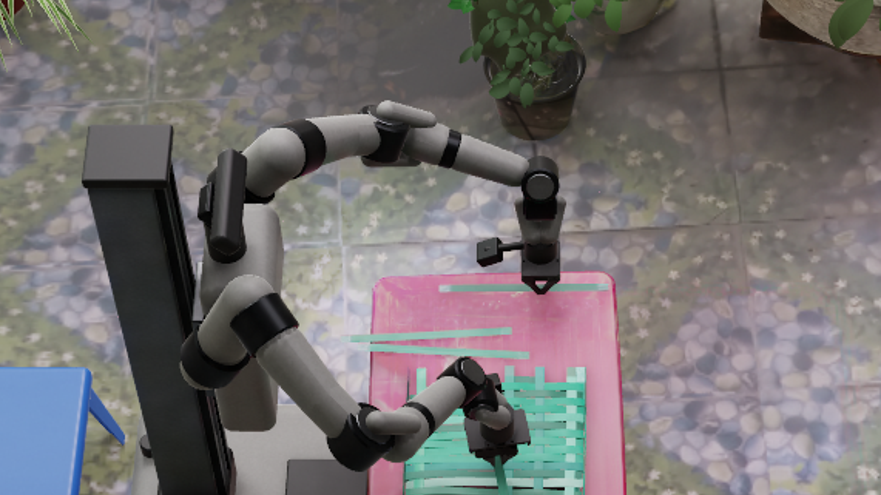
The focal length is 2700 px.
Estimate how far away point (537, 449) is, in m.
4.54
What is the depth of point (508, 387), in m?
4.60
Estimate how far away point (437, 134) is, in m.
4.44
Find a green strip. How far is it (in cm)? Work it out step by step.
Pixel: (477, 352)
Opposite edges: (358, 346), (529, 355)
Size in the image = √((529 - 358)² + (355 - 346)²) = 171 px
Actual size ≈ 29.7 cm
Depth = focal length × actual size / size in the image = 2700 × 29.7 / 171 = 468.9 cm
